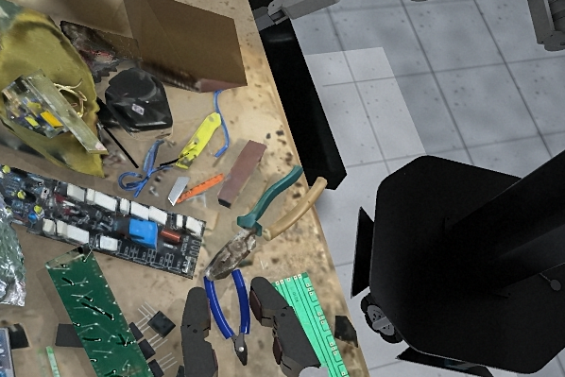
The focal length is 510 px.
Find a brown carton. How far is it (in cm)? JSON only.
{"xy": [208, 65], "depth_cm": 62.8}
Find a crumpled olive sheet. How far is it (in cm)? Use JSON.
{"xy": [32, 41], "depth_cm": 61.4}
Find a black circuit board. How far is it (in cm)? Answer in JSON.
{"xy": [60, 208], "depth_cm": 59.7}
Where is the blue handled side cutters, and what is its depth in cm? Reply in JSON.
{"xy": [238, 349], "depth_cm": 58.0}
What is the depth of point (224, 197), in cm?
64.6
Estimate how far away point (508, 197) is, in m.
1.04
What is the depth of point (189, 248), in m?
0.61
